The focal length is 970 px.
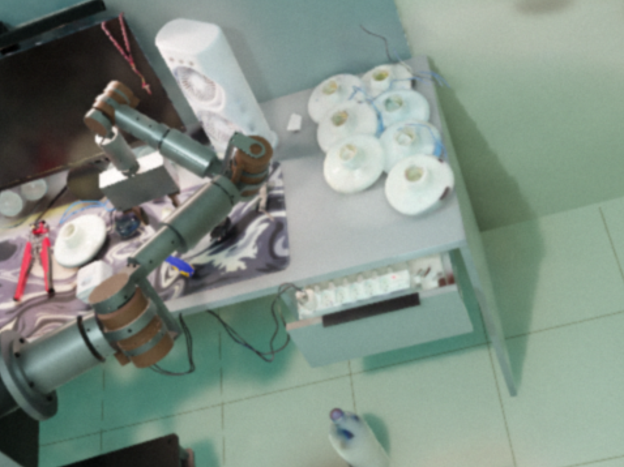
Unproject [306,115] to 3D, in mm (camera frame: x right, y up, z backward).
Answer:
(-14, 270, -2232)

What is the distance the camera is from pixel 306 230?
204.0 centimetres

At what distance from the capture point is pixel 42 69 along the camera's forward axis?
2045 millimetres

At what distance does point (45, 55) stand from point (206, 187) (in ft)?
1.722

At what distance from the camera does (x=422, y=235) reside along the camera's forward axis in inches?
76.40

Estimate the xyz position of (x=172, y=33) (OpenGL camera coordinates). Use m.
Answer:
(-0.285, 0.411, -1.999)

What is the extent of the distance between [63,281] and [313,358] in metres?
0.594

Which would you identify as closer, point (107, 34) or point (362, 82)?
point (107, 34)

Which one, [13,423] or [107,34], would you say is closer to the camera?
[13,423]

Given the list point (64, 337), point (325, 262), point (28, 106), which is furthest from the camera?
point (28, 106)

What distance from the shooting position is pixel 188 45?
1960 millimetres

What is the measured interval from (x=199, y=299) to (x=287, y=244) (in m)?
0.218

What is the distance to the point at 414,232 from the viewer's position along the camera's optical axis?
1950 mm

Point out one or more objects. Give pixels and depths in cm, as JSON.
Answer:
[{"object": "black monitor", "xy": [43, 103], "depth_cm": 210.6}, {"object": "desk drawer", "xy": [371, 337], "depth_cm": 202.5}, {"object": "light fixture", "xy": [414, 107], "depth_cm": 211.1}, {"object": "white double fan", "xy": [196, 71], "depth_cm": 202.8}]

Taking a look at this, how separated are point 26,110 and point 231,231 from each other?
522 mm

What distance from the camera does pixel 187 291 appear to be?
2.042 metres

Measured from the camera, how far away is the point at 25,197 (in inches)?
93.46

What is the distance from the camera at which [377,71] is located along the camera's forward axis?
2.177 metres
